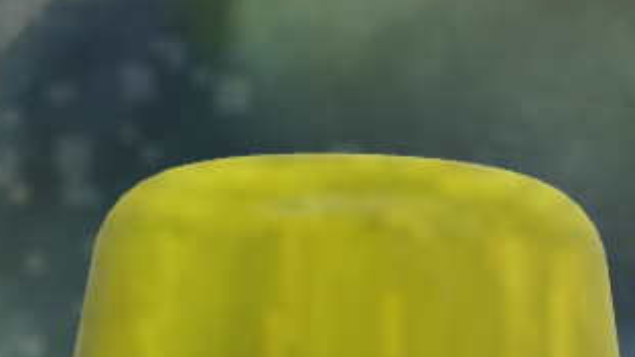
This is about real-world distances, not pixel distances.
[request] So how far is the point at (61, 63) from the point at (416, 102)?
[reply] 7.0 centimeters.
[request] Along the viewing direction, how far away is the point at (313, 163)?
[reply] 14.6 centimeters.
[request] Which of the two, the point at (510, 234) or the point at (55, 278), is further from the camera?
[reply] The point at (55, 278).
[request] The point at (510, 234) and the point at (313, 163): distance?
[reply] 2.0 centimeters.
[request] Quick one: depth of the point at (416, 102)?
[reply] 28.4 centimeters.
[request] farther from camera: the point at (485, 226) or the point at (603, 114)?
[reply] The point at (603, 114).
